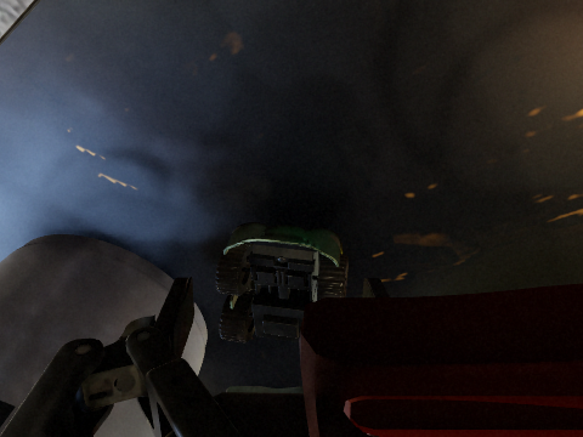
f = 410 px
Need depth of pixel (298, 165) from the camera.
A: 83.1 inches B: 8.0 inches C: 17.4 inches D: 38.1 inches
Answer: B
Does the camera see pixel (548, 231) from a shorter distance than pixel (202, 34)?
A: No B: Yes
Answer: A
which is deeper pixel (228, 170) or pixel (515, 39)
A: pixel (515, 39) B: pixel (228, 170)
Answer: B
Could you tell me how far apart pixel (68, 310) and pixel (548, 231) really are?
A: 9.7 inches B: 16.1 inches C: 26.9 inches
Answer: A
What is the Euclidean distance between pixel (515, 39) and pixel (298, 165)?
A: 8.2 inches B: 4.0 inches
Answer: B
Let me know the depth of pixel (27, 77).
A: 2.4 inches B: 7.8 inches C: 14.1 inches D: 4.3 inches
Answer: B
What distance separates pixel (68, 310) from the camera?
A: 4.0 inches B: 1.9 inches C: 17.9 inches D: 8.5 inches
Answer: D
